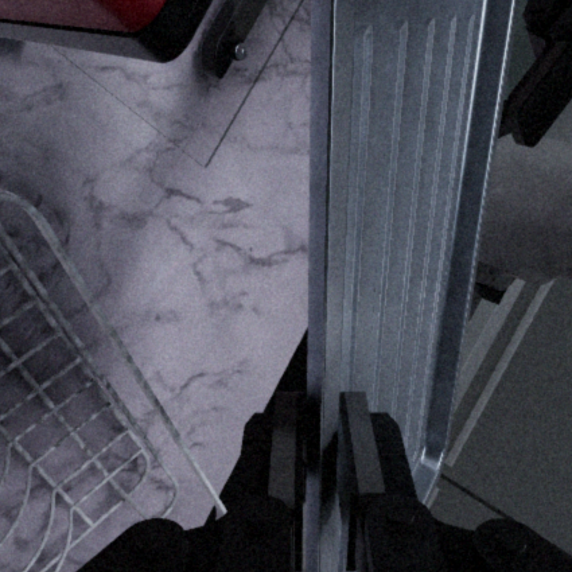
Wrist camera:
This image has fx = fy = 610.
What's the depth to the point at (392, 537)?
about 0.101 m
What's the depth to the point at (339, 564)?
about 0.191 m
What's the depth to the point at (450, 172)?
about 0.216 m
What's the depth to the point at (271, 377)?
about 0.577 m
